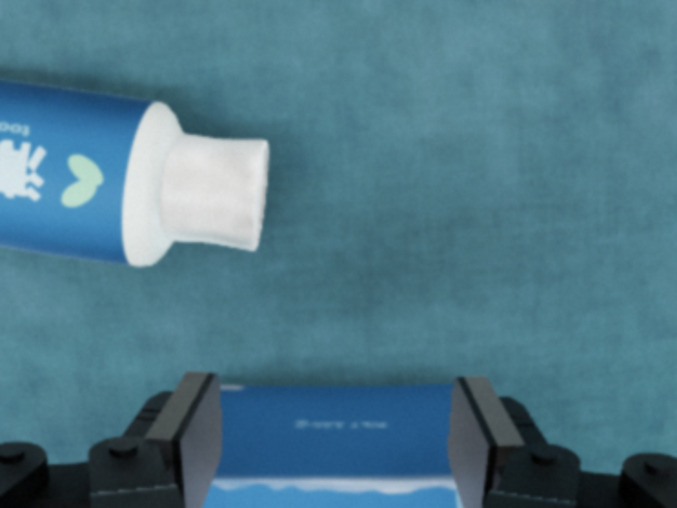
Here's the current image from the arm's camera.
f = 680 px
How far does the camera sit from the spot at pixel <64, 244>?
[A] 253 millimetres [B] 111 millimetres [C] 168 millimetres
[C] 168 millimetres
How far is the spot at pixel <468, 492> from me, looking through this camera?
[A] 386 millimetres [B] 128 millimetres [C] 222 millimetres
[B] 128 millimetres
I wonder if the spot at pixel <93, 479> is further away from the camera than the spot at pixel <13, 177>.
[A] Yes [B] No
[B] No
Let me check the distance from the spot at pixel <212, 397> to the spot at pixel <99, 477>.
[A] 108 millimetres [B] 46 millimetres [C] 70 millimetres
[B] 46 millimetres
Of the spot at pixel <661, 470> and the spot at pixel <212, 397>, which sits deeper in the scene?
[A] the spot at pixel <661, 470> [B] the spot at pixel <212, 397>
[B] the spot at pixel <212, 397>
What is the depth value of the spot at pixel <99, 477>?
[A] 191 millimetres [B] 97 millimetres
[B] 97 millimetres
